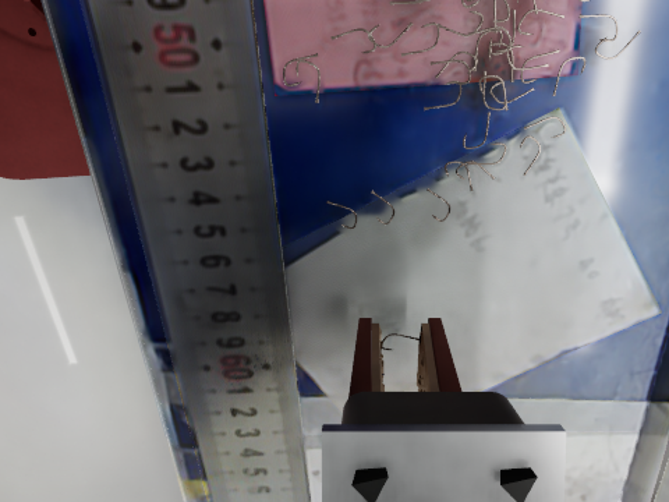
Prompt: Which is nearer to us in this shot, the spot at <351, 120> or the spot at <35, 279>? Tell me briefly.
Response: Looks like the spot at <351, 120>.

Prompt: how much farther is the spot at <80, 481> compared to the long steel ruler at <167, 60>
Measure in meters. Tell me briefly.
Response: Close to 1.240 meters.

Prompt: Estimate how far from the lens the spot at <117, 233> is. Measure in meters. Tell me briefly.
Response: Approximately 0.164 meters.

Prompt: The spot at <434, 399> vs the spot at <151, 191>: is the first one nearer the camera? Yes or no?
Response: Yes

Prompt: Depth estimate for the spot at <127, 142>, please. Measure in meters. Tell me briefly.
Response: Somewhere near 0.149 meters.

